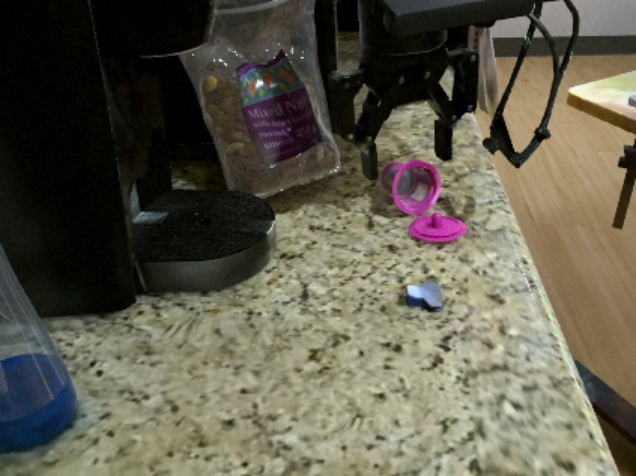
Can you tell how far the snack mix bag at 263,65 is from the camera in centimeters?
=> 63.6 centimetres
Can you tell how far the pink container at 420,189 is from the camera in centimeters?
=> 64.5 centimetres
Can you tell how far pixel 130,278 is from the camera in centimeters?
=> 52.1 centimetres
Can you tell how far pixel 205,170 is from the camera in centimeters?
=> 73.0 centimetres
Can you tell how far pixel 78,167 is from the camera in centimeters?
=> 45.3 centimetres
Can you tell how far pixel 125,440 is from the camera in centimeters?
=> 42.1 centimetres
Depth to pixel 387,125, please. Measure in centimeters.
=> 80.9 centimetres
